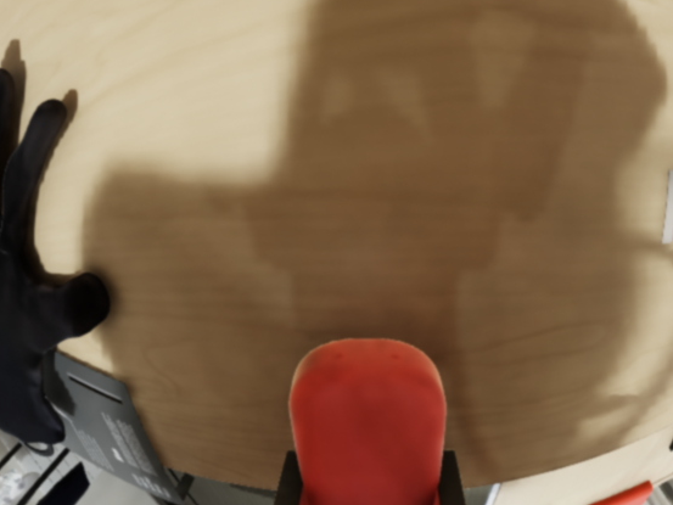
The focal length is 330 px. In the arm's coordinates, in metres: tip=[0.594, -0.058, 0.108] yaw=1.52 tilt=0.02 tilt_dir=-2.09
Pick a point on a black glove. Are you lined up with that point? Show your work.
Black glove: pixel (20, 329)
Going straight down, the gripper lands at: (373, 413)
Gap right in the image ≈ -0.179 m
Gap up in the image ≈ 0.027 m
Image right, in the arm's axes = (cos(yaw), sin(yaw)) = (cos(1.52), sin(1.52)) = (0.051, 0.999)
Image up, in the arm's axes = (-sin(yaw), cos(yaw)) = (-0.999, 0.051)
Move = gap right × image right + gap up × image up = -0.179 × (0.051, 0.999) + 0.027 × (-0.999, 0.051) = (-0.036, -0.177) m
Goal = tip + move = (0.594, -0.058) + (-0.036, -0.177) = (0.558, -0.235) m
Length of the move = √((-0.036)² + (-0.177)²) = 0.181 m
Lined up (within 0.02 m)? 0.181 ≥ 0.02, so no
